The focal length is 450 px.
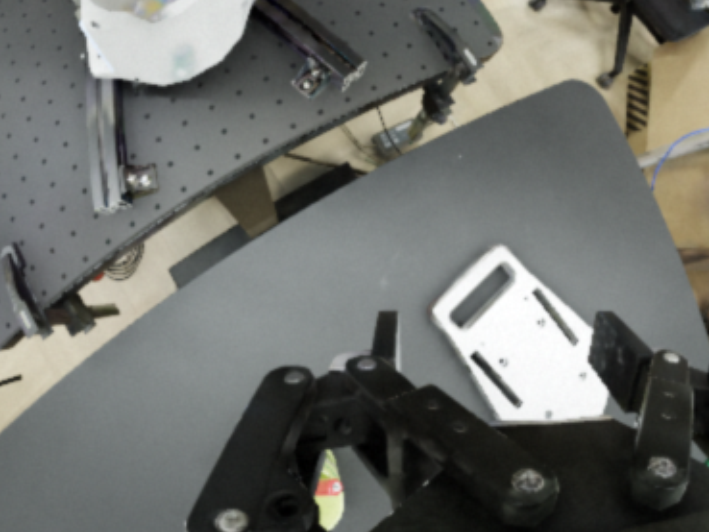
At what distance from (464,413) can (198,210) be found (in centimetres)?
126.7

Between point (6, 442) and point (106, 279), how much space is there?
0.81 metres

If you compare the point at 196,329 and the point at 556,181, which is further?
the point at 556,181

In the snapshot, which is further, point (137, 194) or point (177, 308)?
point (177, 308)

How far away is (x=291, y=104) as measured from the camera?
0.42 m

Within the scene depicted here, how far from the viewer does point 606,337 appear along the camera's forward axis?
0.13 metres

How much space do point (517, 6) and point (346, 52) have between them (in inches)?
54.42

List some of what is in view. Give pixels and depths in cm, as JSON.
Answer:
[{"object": "silver metal plate", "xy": [535, 363], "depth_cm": 51.3}]

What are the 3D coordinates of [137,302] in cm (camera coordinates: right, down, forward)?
(-63.7, 8.9, 120.8)

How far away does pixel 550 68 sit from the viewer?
1392 mm

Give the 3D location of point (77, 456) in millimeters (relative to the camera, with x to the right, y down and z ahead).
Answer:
(-364, 224, 465)

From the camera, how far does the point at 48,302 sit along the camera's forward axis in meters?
0.39

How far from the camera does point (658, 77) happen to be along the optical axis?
1.17 m

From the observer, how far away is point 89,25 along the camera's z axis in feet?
0.95

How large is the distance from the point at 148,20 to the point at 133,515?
543 mm

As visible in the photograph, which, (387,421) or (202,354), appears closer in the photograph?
(387,421)

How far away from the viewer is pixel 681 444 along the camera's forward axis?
0.06 metres

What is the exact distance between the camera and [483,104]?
135.3 centimetres
